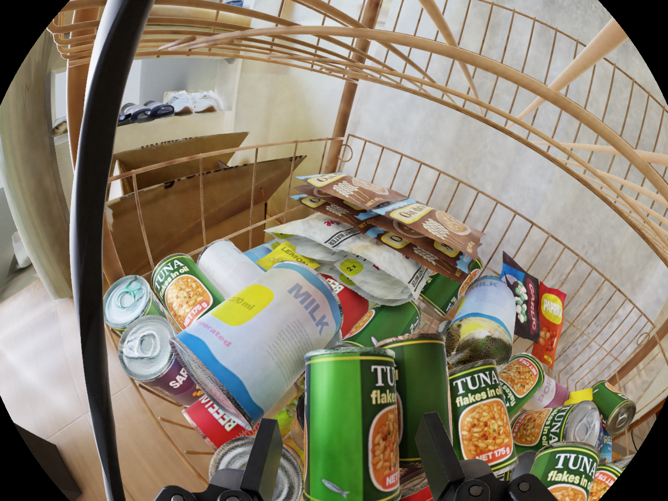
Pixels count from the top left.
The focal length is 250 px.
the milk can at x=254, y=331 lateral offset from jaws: Left by 5.0 cm.
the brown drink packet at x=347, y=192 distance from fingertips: 22.8 cm.
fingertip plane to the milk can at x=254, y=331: 3.5 cm.
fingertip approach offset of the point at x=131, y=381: 2.2 cm.
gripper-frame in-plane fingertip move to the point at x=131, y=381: Left by 15.3 cm, down by 1.7 cm.
